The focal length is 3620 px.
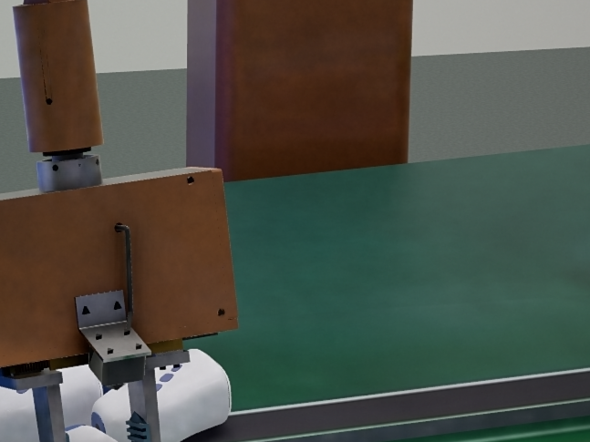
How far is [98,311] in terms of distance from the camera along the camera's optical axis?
1.912 meters

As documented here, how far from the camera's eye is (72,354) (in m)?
1.909

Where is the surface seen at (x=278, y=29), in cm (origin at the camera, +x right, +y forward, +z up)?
(-1.1, 251.2, 13.3)

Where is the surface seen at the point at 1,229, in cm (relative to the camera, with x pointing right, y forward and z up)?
(-15.3, 189.0, -0.4)

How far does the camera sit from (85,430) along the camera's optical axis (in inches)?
77.58

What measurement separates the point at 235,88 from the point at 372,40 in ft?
0.333

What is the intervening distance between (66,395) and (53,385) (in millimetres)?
134

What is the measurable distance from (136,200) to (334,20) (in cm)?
62.1

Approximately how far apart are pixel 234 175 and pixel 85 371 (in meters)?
0.501

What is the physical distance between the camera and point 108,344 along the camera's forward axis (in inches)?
74.63

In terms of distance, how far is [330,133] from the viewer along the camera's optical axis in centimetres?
254.9

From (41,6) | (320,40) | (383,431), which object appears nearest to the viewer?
(41,6)

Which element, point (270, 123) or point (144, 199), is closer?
point (144, 199)

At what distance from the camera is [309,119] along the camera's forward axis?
100.06 inches

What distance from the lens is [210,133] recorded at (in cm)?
256.3

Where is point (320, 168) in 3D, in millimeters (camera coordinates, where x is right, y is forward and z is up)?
(18, 2557, 37)

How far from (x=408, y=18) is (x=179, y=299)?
2.112 feet

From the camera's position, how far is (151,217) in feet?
6.315

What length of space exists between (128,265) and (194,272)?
0.043 meters

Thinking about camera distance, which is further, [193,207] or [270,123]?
[270,123]

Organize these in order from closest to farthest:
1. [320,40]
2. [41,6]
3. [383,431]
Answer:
[41,6]
[383,431]
[320,40]

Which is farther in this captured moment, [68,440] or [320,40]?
[320,40]

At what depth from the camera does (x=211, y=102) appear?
100.49 inches
